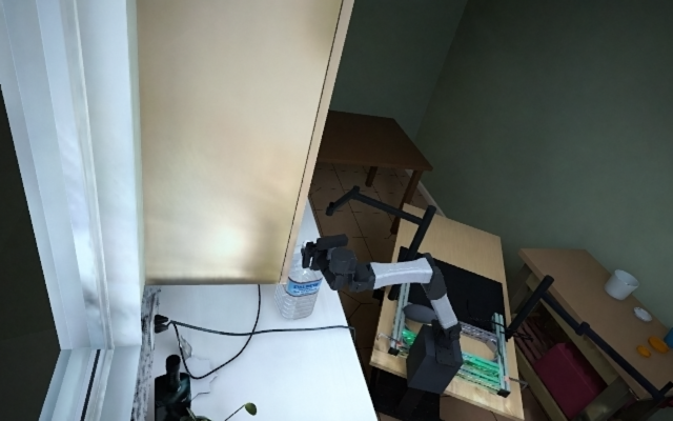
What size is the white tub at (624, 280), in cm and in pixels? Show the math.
True size ~ 16.5 cm
Edges: (609, 295), (630, 274)
Size in the image = sqrt((630 - 609)**2 + (295 - 274)**2) = 30 px
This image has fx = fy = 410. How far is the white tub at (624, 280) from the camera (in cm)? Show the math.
Depth = focal length * true size / size in the image = 410 * 16.5 / 30 = 225.5 cm
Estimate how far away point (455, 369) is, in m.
1.517
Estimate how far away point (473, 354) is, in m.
1.810
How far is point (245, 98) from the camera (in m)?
0.702
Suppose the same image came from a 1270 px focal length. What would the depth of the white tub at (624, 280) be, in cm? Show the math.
Depth = focal length * true size / size in the image = 1270 * 16.5 / 30 = 698.5 cm
